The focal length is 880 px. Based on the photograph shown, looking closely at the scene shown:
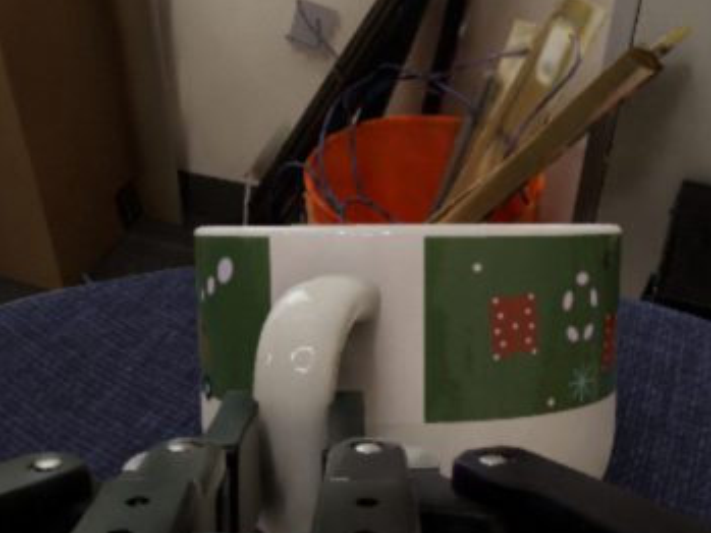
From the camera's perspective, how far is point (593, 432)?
8.65 inches

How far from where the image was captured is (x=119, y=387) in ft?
1.091

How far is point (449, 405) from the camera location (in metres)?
0.199

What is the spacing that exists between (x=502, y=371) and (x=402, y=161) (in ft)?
3.652

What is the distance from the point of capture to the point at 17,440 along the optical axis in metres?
0.312

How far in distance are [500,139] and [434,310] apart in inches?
38.84

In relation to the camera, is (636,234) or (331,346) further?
(636,234)

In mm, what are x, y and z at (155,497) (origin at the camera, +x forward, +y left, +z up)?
(105, 23, -27)

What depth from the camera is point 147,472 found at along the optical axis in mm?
124

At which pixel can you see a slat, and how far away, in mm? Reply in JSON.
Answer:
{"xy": [591, 102], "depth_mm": 844}

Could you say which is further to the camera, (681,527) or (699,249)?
(699,249)

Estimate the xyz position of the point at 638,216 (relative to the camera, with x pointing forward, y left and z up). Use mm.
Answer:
(1015, -326, 58)

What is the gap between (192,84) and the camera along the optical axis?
4.987ft

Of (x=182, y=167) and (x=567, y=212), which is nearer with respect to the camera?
(x=567, y=212)

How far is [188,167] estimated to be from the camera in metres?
1.639

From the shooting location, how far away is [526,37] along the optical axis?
3.769 feet

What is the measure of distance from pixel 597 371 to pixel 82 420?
189mm

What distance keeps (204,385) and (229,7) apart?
4.131ft
